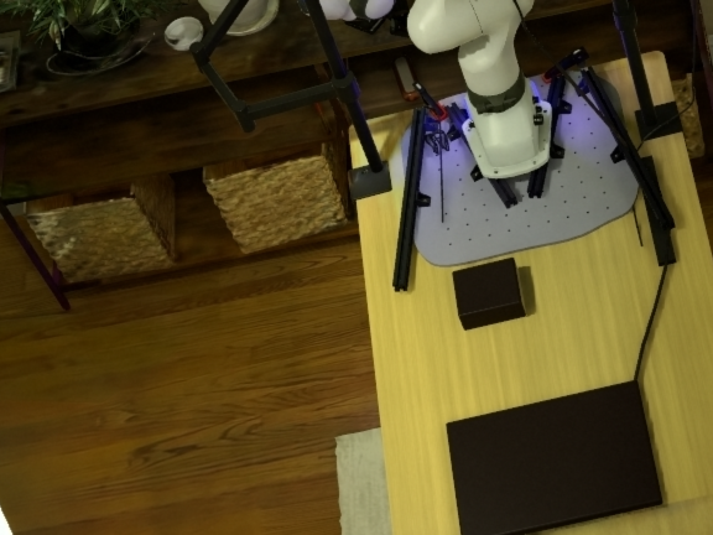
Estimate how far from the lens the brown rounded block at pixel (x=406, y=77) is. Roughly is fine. 5.3m
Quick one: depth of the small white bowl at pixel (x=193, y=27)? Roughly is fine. 5.1m
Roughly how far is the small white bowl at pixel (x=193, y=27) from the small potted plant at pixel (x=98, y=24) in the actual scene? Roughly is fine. 0.2m
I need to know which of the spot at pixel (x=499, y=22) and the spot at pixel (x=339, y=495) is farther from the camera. the spot at pixel (x=339, y=495)
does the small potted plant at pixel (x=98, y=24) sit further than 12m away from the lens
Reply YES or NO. NO
